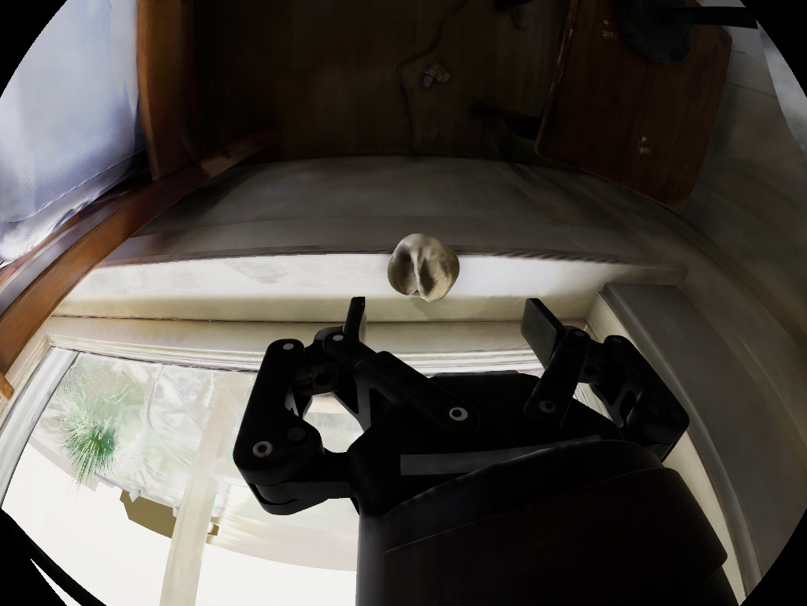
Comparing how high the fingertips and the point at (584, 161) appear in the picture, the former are lower.
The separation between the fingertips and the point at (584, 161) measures 0.389 m.
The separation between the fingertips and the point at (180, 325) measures 0.336 m.
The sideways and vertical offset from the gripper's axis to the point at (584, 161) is 0.259 m right and 0.104 m up.
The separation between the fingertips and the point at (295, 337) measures 0.197 m.
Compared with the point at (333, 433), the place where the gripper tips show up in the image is higher.
